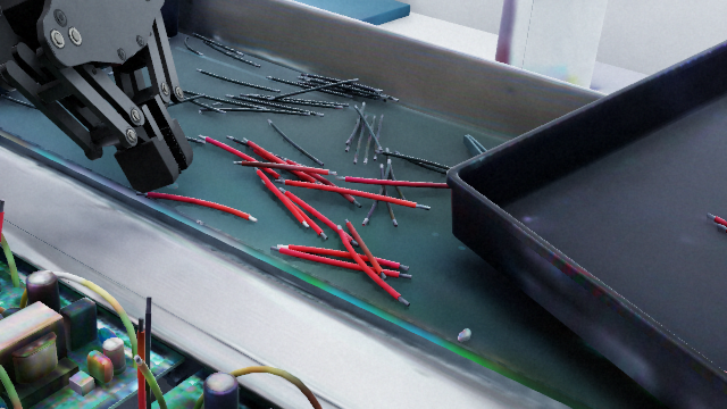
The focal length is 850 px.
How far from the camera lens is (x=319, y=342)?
0.931 ft

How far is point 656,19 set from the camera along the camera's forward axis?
73.8cm

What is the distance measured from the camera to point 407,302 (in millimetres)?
288

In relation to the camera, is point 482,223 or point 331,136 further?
point 331,136

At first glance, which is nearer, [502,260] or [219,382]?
[219,382]

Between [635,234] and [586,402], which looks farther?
[635,234]

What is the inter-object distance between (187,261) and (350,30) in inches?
7.33

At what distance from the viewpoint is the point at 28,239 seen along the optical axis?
0.327 m

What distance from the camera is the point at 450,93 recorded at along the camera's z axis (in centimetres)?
42.9

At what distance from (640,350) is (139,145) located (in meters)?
0.189

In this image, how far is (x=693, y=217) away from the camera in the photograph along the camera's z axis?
312 mm

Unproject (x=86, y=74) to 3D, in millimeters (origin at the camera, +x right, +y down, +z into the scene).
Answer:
(-94, -44, 289)

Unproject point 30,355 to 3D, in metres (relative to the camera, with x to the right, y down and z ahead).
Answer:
(-0.099, 0.045, 0.254)

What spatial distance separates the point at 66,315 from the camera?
0.274 m

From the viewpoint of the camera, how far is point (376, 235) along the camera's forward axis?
1.079 ft

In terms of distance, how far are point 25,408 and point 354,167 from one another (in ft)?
0.574

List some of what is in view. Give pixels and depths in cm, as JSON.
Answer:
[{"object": "red wire", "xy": [174, 198], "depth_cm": 34.0}, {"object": "loose black wires", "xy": [378, 93], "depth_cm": 44.7}]

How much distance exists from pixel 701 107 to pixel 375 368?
19.6cm
